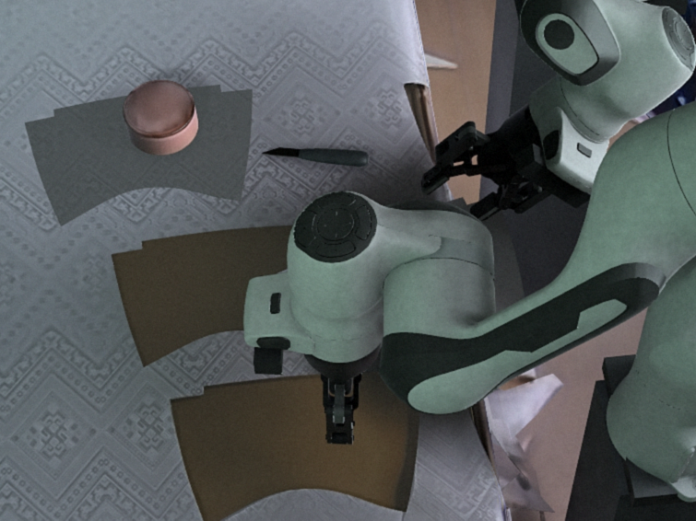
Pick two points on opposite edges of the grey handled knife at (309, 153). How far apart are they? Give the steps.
Actual size ≈ 12.6 cm
Endpoints: (268, 150), (368, 159)
Size in pixels = √((368 − 268)² + (159 − 150)²) = 100 px
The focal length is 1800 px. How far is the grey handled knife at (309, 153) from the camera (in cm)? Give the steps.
Distance = focal length × actual size / size in pixels = 1800 × 12.6 / 100 = 226.8 cm
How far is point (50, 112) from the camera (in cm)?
229.0
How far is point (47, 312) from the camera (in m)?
2.129
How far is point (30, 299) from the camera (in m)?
2.140
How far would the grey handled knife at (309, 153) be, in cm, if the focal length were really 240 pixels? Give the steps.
Distance = focal length × actual size / size in pixels = 240 × 12.6 / 100 = 30.2 cm
